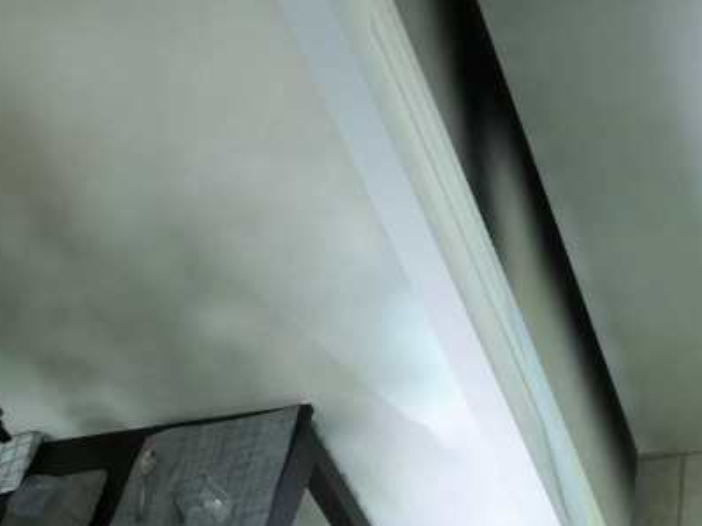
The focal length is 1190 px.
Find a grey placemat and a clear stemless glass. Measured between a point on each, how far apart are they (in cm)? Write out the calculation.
Grey placemat: pixel (261, 460), depth ≈ 214.7 cm
Clear stemless glass: pixel (215, 511), depth ≈ 197.4 cm
Gap across the image ≈ 8.8 cm
Depth gap = 214.7 - 197.4 = 17.3 cm
Straight-line distance = √(gap across the image² + depth gap²) = √(8.8² + 17.3²) = 19.4 cm
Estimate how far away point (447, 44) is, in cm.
198.0
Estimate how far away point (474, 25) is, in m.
2.127
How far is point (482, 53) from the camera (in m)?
2.154
